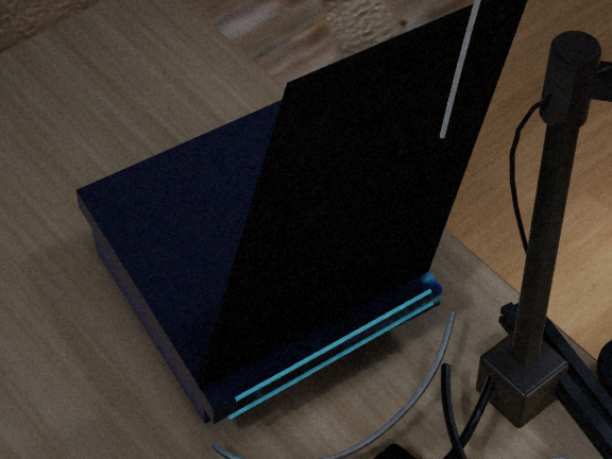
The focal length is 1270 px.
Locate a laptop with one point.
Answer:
(312, 222)

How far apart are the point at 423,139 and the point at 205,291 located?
0.758 feet

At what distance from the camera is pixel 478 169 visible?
230.0cm

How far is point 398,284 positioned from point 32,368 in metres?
0.33

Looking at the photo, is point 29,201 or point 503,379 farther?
point 29,201

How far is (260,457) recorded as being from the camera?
107.1cm

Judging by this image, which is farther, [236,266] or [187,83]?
[187,83]

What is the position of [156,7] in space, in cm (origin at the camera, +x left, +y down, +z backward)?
(16.6, -24.7, -142.1)

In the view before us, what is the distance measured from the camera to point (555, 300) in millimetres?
2116

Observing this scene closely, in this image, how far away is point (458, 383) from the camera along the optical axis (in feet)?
3.66

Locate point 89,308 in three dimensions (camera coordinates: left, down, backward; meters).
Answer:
(0.197, 0.072, -1.168)

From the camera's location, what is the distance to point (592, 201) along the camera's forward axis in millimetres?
2248

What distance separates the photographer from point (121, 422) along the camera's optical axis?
1094 mm

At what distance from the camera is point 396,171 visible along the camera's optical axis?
1028mm

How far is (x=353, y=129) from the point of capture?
98.3 centimetres

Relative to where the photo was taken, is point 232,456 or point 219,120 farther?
point 219,120

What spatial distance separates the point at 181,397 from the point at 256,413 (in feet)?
0.22

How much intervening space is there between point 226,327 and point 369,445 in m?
0.17
